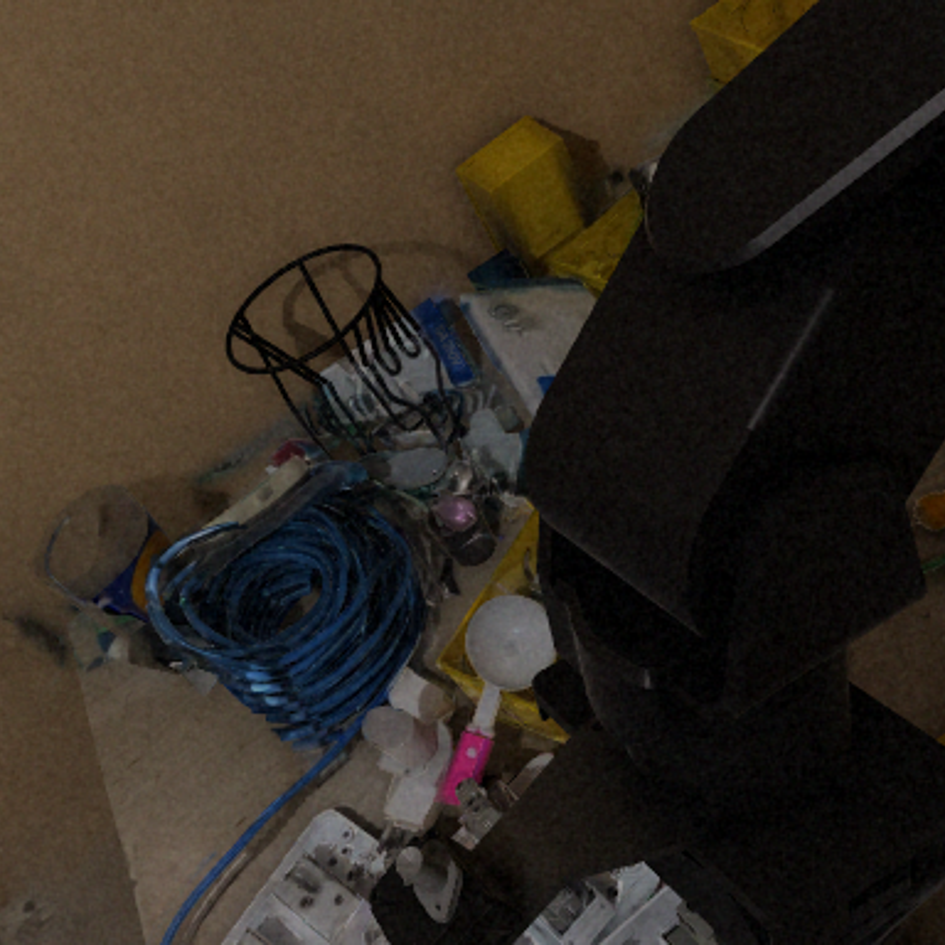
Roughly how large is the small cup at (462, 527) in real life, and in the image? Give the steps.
Actual span ≈ 4.4 cm
Edges: (434, 499), (490, 555)
Apparent span = √((490 − 434)² + (555 − 499)²) = 79 px
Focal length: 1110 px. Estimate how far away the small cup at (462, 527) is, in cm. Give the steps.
Distance from the camera = focal length × actual span / apparent span = 1110 × 4.4 / 79 = 61.8 cm
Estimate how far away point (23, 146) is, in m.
0.619
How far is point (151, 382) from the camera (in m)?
0.720
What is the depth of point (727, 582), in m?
0.223
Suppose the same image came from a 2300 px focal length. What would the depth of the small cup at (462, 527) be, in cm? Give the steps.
Distance from the camera = focal length × actual span / apparent span = 2300 × 4.4 / 79 = 128.1 cm
